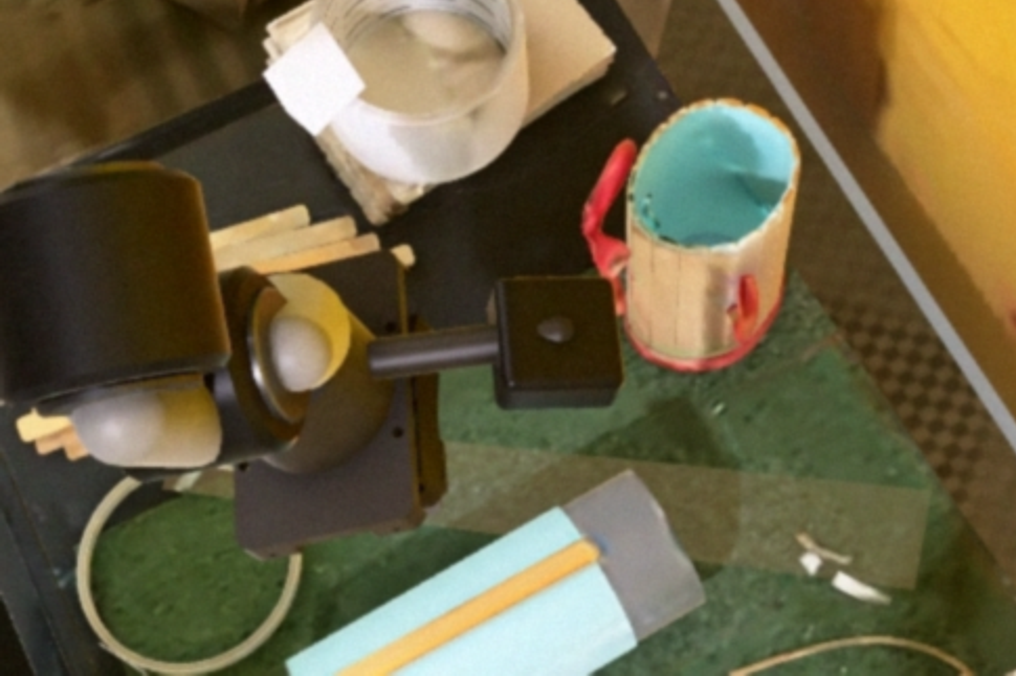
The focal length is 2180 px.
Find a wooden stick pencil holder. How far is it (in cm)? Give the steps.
Position in the image: (730, 268)
Opposite edges: (582, 217), (787, 245)
Size in the image = sqrt((787 - 582)^2 + (245 - 217)^2) = 207 px
Actual size: about 8.7 cm
Distance = focal length * actual size / size in the image = 2180 * 8.7 / 207 = 91.6 cm
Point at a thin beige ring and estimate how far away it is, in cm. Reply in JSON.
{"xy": [225, 660], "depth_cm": 92.4}
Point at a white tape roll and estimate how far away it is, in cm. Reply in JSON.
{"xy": [430, 155], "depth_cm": 97.7}
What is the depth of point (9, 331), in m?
0.589
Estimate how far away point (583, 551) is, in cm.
88.1
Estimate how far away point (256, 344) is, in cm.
64.1
